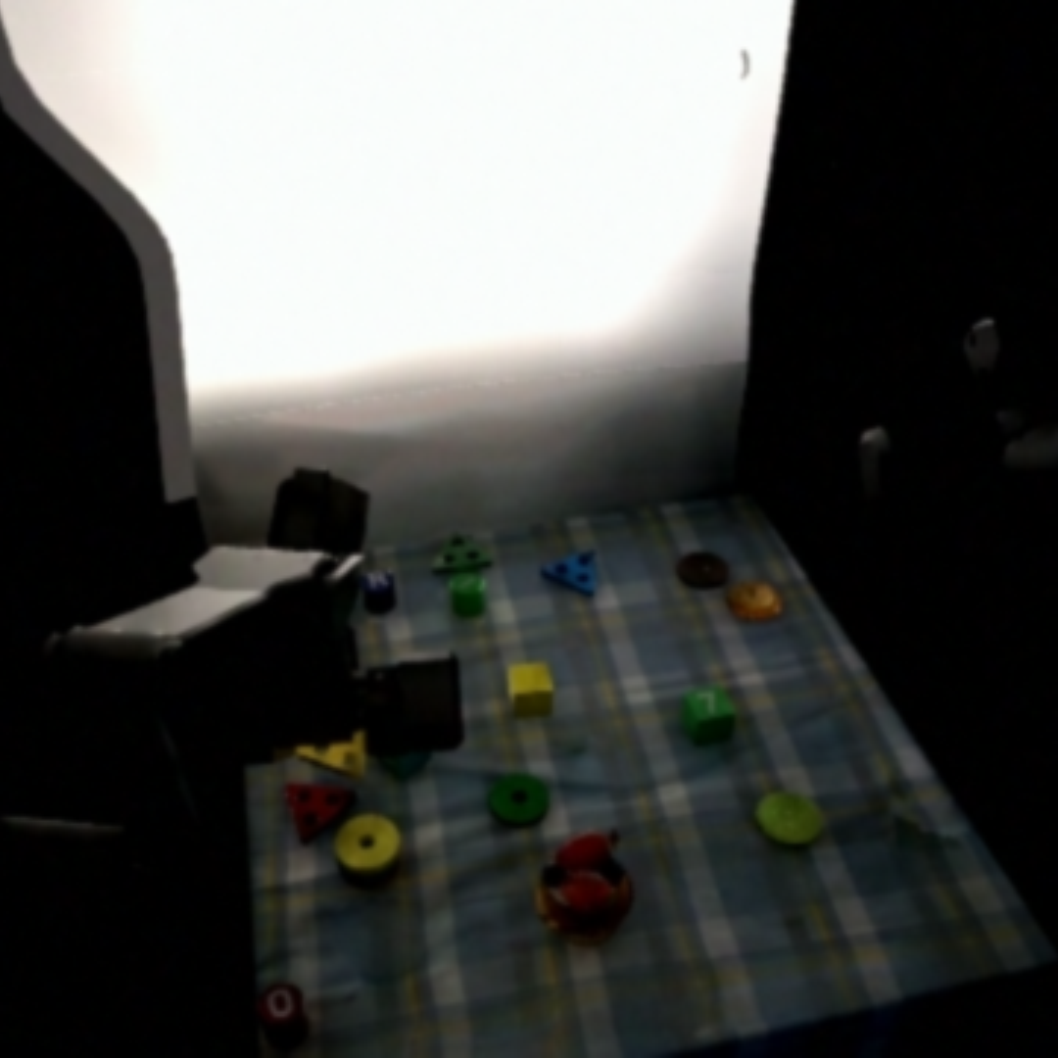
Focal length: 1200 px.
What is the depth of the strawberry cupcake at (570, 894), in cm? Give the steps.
Real span ≈ 6.7 cm
Opposite edges: (535, 906), (631, 876)
Span in the image = √((631 − 535)² + (906 − 876)²) = 101 px
Depth = focal length × real span / span in the image = 1200 × 6.7 / 101 = 79.6 cm
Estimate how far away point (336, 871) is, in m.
0.834
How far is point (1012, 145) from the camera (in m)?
1.086
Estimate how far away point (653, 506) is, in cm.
113.0
